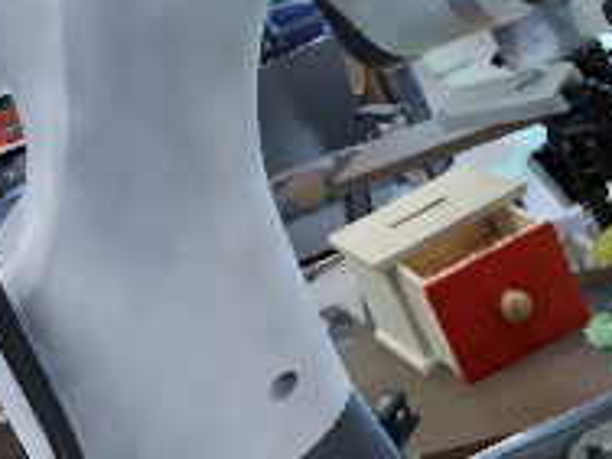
Quick one: the spot at pixel (265,236) nearer the lens than the wooden box at pixel (473,336)?
A: Yes B: No
A

Quick one: the spot at pixel (587,183) nearer the lens than the spot at pixel (480,428)?
A: No B: Yes
A

depth from camera for the spot at pixel (584,43)
A: 42.4 in B: 19.4 in
A

Find the distance between the wooden box at pixel (473,336) and the spot at pixel (587,183).
A: 7.7 in B: 11.4 in
A

Distance of the spot at pixel (265,236) relative to the spot at pixel (480,428)?
A: 23.1 in B: 34.2 in
A

How far is it from the spot at pixel (346,4) over to the spot at pixel (418,50)?
A: 1.7 in B: 4.7 in C: 7.7 in D: 2.8 in
D

